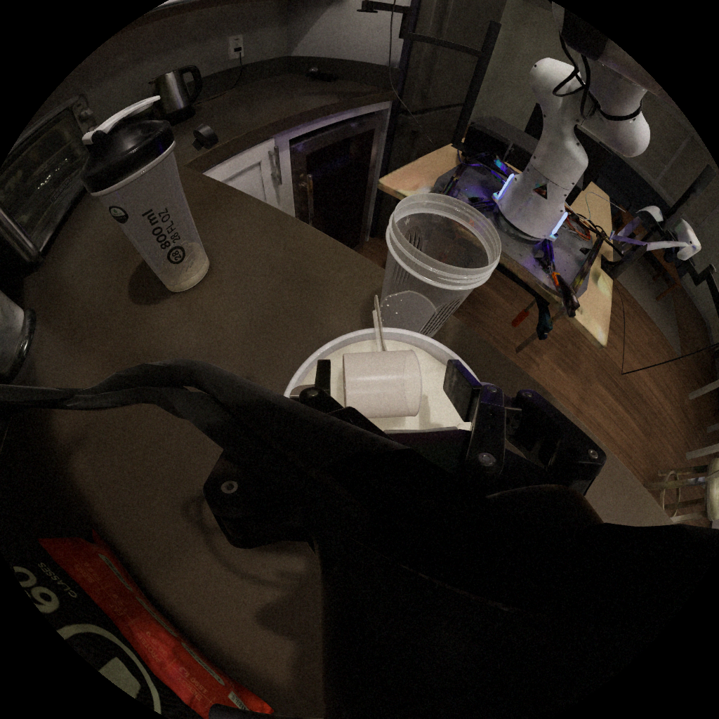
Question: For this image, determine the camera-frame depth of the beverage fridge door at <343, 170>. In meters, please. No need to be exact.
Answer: 0.92

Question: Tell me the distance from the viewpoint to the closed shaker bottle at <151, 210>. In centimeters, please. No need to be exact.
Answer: 18

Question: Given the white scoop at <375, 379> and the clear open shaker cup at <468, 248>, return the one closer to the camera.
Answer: white scoop

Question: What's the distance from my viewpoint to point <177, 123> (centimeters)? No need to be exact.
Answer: 54

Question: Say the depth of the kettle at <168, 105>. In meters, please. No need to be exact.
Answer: 0.47

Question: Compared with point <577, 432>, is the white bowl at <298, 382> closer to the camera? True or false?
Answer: false

